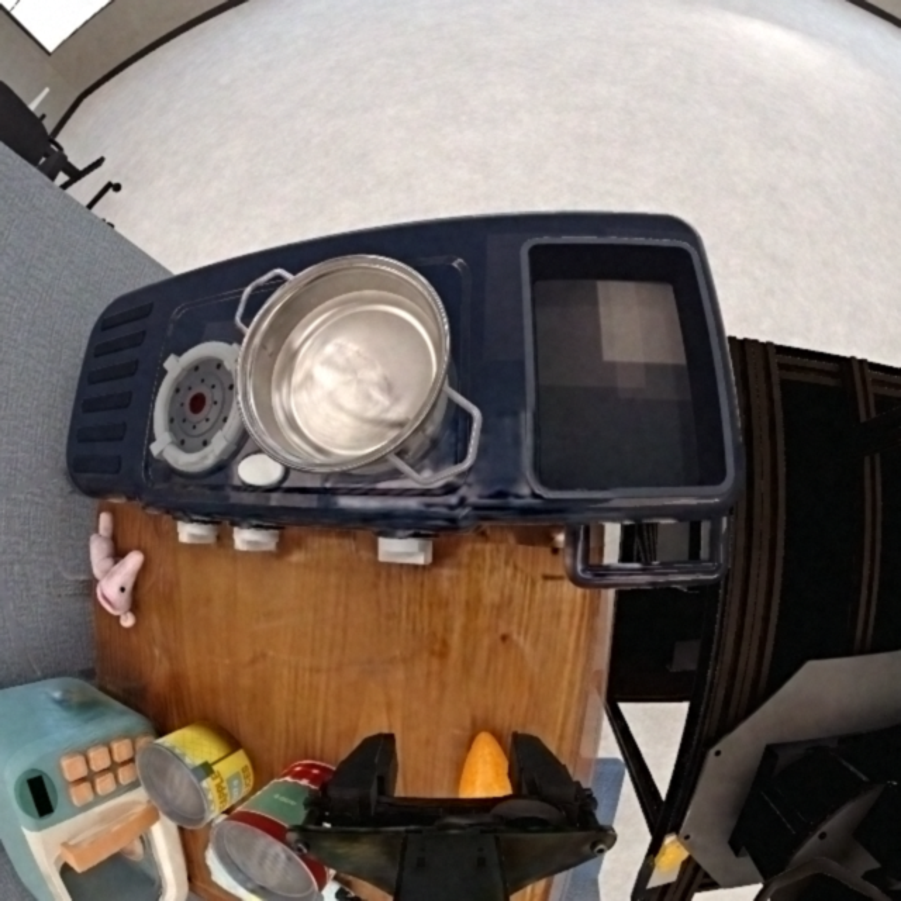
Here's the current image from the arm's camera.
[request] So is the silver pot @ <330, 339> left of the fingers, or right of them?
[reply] left
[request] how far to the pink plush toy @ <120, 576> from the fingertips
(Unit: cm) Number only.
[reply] 27.2
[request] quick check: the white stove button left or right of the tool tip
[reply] left
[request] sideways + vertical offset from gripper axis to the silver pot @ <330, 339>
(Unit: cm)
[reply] 6.3 to the left and 19.1 up
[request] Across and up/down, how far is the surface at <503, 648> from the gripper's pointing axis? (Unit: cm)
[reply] 2.7 to the right and 3.0 up
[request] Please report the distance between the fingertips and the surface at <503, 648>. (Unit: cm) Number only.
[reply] 7.1
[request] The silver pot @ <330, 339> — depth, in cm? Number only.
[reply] 21.4
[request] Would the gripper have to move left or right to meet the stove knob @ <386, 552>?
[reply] left
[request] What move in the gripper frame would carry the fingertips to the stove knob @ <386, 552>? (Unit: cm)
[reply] 3.4 to the left, 8.4 up and 5.2 forward
